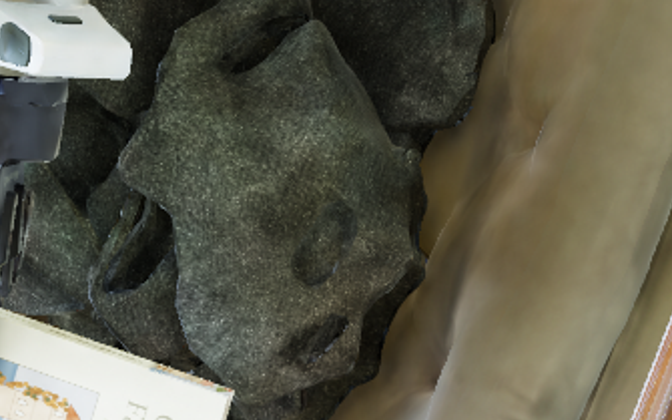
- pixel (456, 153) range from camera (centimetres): 268
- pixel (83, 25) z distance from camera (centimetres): 235
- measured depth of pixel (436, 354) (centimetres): 258
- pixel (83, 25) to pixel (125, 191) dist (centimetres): 26
